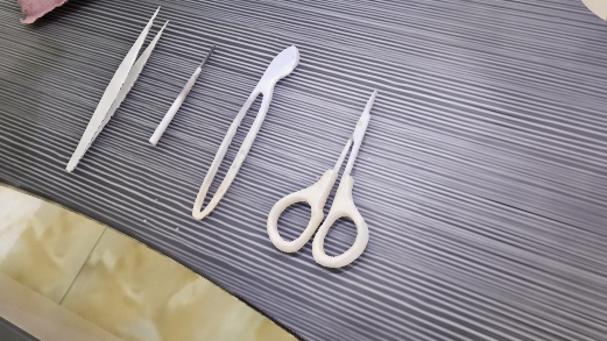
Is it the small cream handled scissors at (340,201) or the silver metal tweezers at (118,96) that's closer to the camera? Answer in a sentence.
The small cream handled scissors sit closer.

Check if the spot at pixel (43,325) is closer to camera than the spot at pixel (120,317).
yes

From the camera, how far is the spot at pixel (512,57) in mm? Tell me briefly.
Looks like 263 mm.

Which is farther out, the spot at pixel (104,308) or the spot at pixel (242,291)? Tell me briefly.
the spot at pixel (104,308)

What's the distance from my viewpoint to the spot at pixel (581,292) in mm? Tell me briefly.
Roughly 206 mm from the viewpoint.

